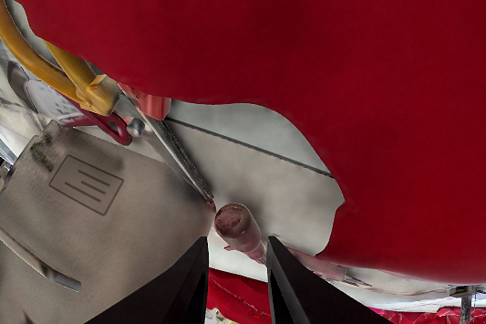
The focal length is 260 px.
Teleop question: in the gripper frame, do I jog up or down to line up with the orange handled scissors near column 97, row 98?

up

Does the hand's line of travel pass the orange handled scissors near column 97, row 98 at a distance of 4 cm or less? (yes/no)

no

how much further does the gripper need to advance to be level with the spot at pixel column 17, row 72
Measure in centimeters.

3.8 cm

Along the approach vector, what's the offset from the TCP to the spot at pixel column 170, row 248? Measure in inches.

0.3 in

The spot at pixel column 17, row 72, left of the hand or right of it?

left

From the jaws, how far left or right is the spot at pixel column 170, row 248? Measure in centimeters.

3.4 cm to the left

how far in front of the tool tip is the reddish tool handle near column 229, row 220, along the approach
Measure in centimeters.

2.4 cm

